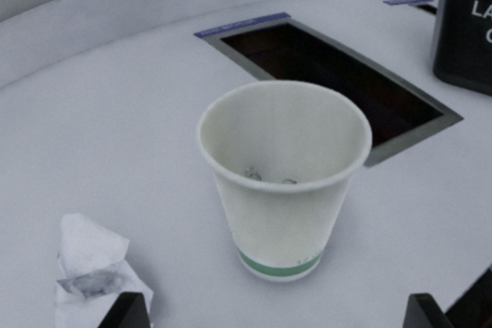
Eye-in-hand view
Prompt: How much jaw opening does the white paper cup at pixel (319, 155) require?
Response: 8.1 cm

